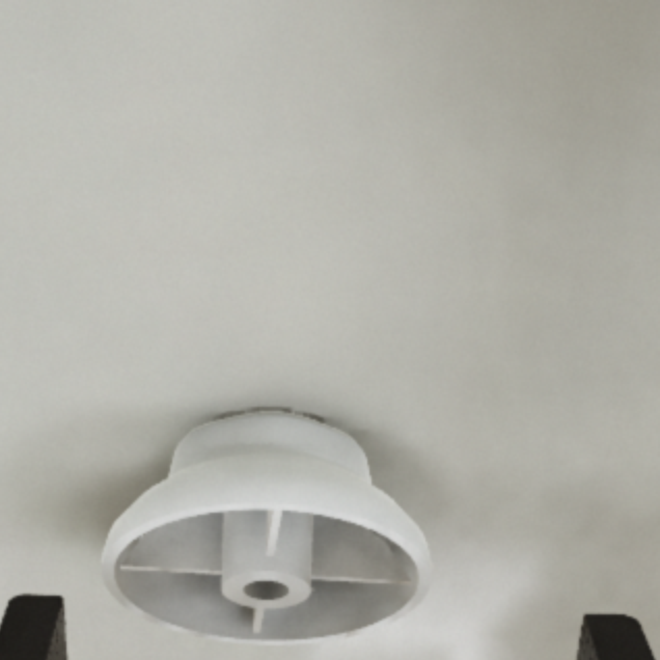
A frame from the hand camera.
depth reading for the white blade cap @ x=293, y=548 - 194 millimeters
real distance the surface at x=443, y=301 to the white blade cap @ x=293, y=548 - 46 millimeters
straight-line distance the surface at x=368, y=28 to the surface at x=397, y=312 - 51 millimeters
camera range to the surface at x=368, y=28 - 137 millimeters
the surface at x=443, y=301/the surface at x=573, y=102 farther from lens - the surface at x=443, y=301
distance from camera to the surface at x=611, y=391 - 195 millimeters
